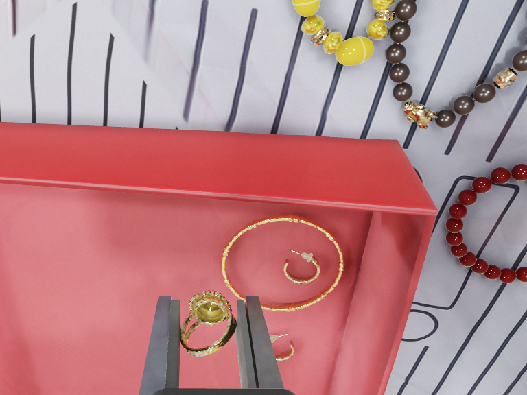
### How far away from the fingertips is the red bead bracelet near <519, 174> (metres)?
0.151

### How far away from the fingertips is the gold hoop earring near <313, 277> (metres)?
0.104

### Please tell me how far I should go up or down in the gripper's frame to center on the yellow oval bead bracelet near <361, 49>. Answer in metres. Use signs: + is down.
-0.074

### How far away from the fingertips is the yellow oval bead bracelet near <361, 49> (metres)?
0.113

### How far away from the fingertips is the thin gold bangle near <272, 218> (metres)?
0.083

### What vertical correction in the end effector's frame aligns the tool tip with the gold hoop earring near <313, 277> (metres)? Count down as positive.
0.042

